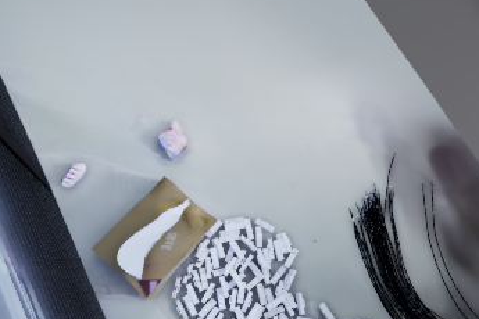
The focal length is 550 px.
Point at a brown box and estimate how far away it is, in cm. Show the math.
Pixel: (140, 239)
Endpoints: (121, 274), (190, 199)
Apparent span = √((190 - 121)² + (274 - 199)²) = 102 px
True span ≈ 12.8 cm
Depth = focal length × true span / apparent span = 550 × 12.8 / 102 = 69.0 cm
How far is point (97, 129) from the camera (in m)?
0.828
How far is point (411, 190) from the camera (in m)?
0.838
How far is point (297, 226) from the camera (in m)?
0.801
